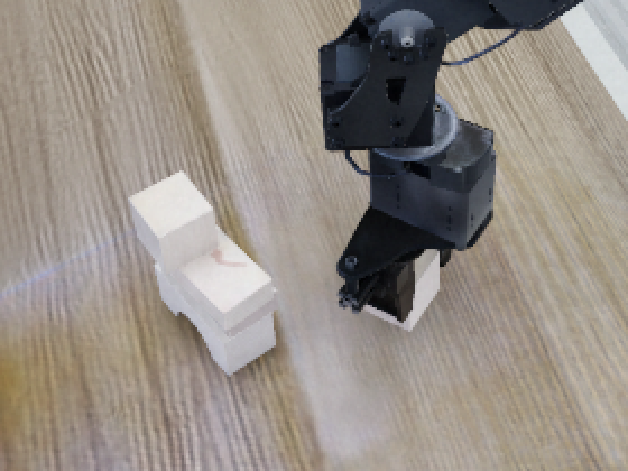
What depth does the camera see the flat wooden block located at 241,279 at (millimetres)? Around 544 mm.
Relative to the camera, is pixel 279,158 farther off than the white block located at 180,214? Yep
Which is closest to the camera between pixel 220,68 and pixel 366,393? Pixel 366,393 sits closer.
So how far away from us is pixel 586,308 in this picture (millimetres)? 600 mm from the camera.
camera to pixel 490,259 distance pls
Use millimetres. Depth: 623 mm.
